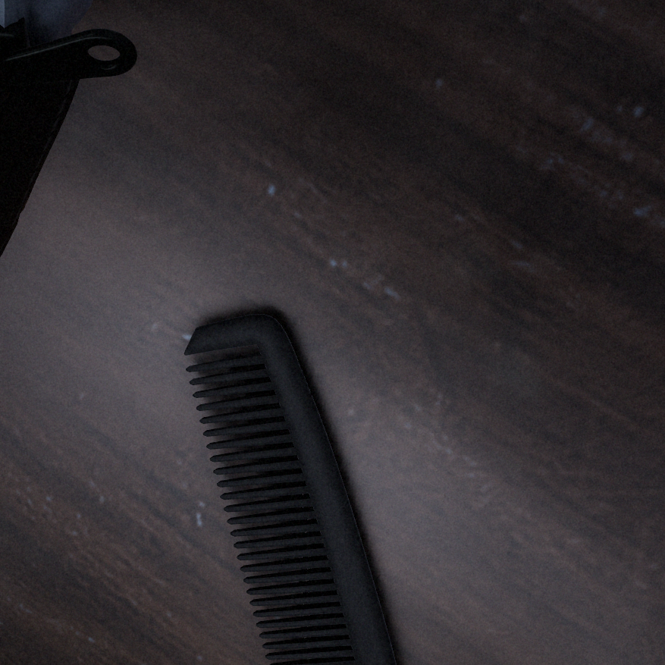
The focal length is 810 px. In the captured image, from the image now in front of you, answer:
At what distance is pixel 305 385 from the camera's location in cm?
16.2

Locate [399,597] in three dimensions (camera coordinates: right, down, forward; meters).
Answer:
(0.014, 0.058, 0.177)

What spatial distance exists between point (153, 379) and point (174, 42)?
6.8cm

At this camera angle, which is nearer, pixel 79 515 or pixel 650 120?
pixel 650 120

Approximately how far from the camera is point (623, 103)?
144 millimetres

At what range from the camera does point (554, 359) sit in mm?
158

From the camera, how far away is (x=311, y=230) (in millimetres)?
157

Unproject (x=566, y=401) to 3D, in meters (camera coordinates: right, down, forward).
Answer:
(0.046, 0.014, 0.160)

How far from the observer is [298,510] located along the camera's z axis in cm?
17.1

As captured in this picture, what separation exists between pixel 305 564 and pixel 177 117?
0.10 metres

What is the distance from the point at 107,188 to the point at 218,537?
7.9cm

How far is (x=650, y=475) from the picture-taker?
162 mm

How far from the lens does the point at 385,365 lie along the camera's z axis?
0.534 ft

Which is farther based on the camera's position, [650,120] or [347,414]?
[347,414]

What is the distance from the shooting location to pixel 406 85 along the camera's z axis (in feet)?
0.48

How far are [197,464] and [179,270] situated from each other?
0.04 m
